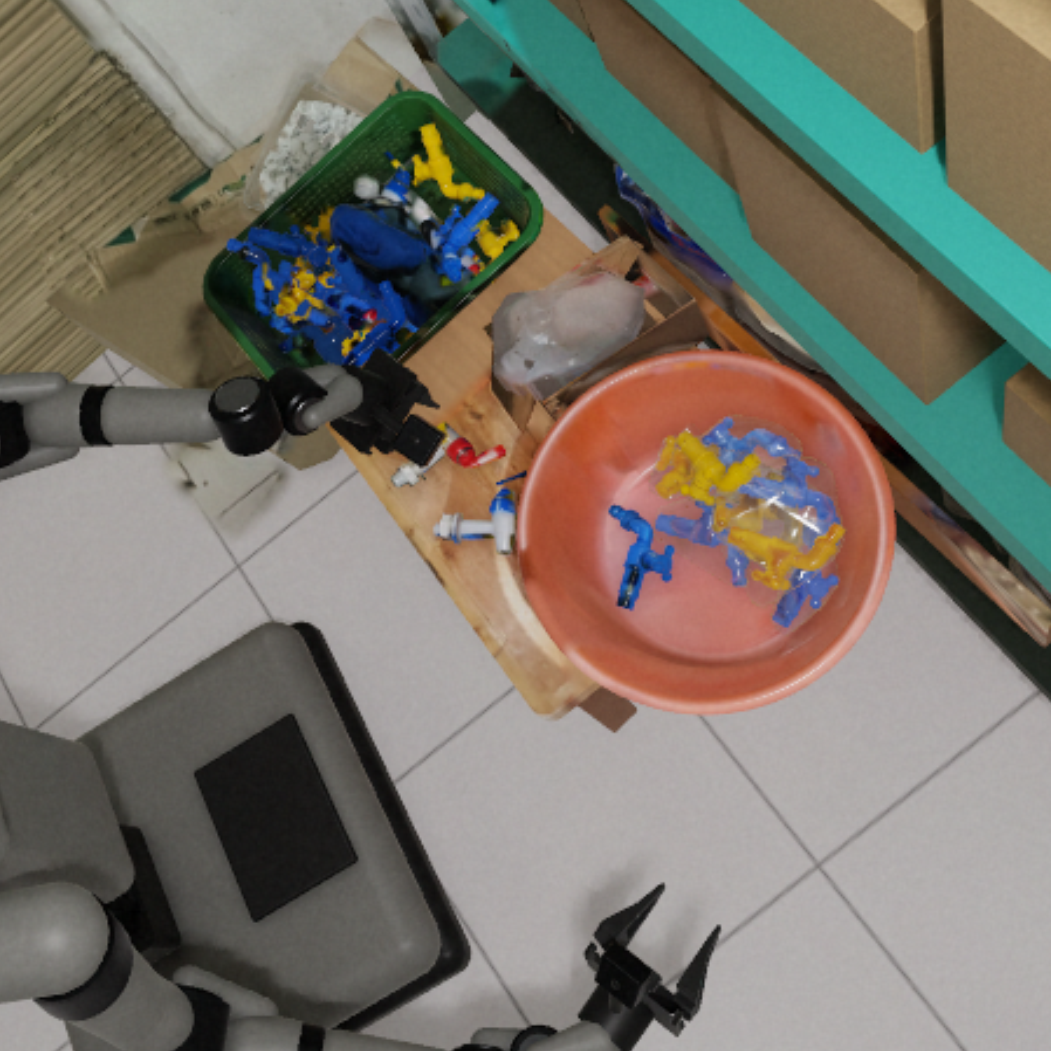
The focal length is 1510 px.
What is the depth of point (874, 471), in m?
1.476
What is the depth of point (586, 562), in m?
1.625
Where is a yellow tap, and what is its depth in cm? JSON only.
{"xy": [712, 466], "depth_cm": 156.5}
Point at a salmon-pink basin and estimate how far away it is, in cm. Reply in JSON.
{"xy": [614, 452], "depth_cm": 164.7}
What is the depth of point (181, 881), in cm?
185.9
